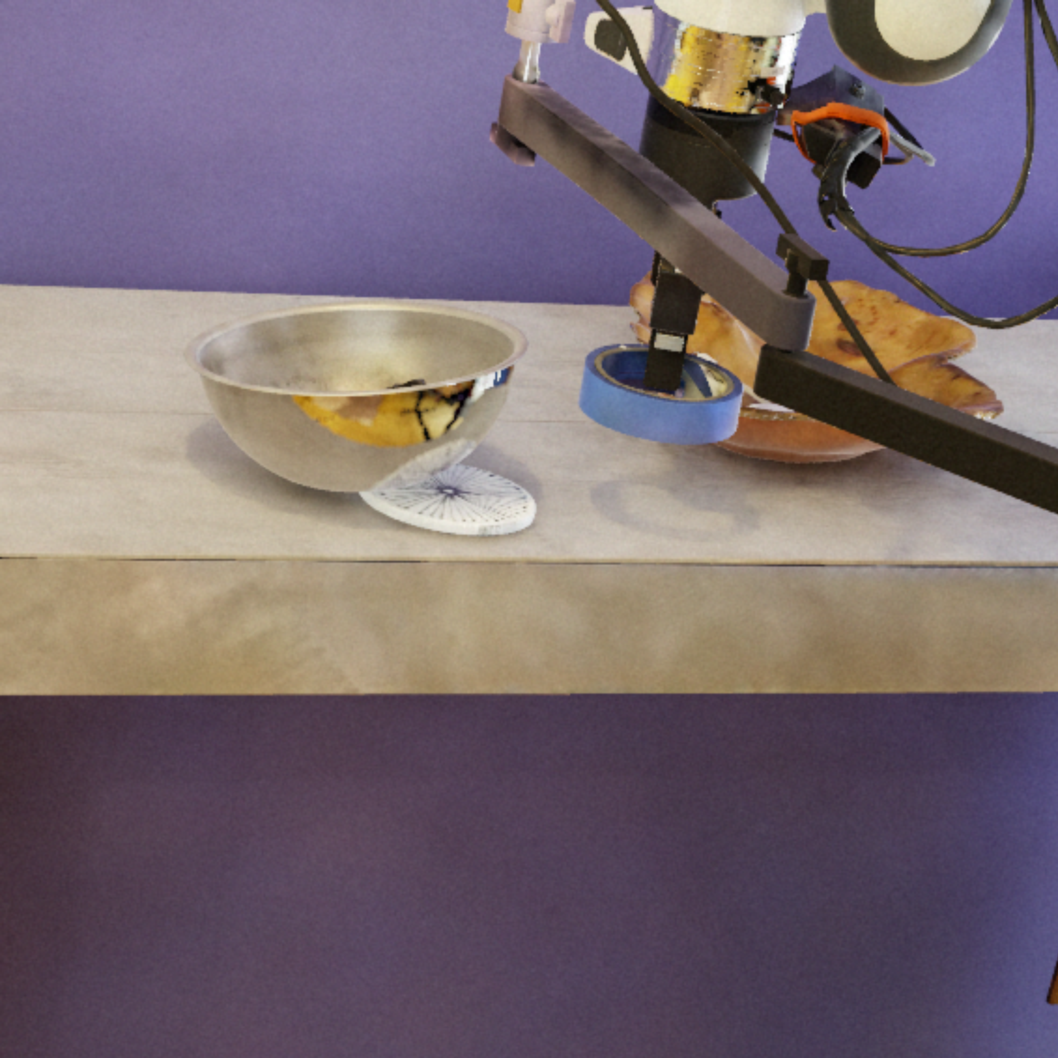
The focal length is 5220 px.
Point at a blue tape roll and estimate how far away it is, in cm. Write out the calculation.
Pixel: (604, 382)
Opposite edges: (581, 377), (740, 412)
Apparent span = sqrt((740 - 581)^2 + (412 - 377)^2) = 163 px
Actual span ≈ 9.4 cm
Distance from the camera = focal length * actual span / apparent span = 5220 * 9.4 / 163 = 301.0 cm
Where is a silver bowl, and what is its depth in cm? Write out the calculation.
Pixel: (344, 417)
Opposite edges: (205, 396), (507, 396)
Apparent span = 507 - 205 = 302 px
Actual span ≈ 17.2 cm
Distance from the camera = focal length * actual span / apparent span = 5220 * 17.2 / 302 = 297.3 cm
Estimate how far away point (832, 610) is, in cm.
307.9
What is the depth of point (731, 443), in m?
3.20
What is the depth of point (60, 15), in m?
3.22
